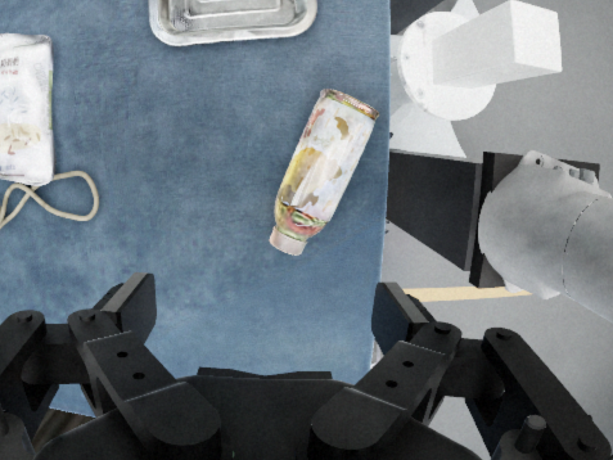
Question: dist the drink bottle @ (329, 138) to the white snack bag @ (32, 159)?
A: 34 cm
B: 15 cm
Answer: A

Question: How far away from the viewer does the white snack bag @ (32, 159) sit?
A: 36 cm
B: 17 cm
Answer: A

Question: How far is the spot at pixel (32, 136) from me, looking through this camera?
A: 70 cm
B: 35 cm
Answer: B

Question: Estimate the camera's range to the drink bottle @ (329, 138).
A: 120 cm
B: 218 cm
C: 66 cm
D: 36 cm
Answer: D

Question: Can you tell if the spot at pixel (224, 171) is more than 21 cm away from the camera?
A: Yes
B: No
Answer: A

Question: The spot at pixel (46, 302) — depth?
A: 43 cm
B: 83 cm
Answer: A

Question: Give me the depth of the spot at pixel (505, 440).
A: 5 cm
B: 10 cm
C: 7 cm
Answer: C

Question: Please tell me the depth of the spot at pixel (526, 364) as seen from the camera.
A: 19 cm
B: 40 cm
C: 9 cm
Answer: C

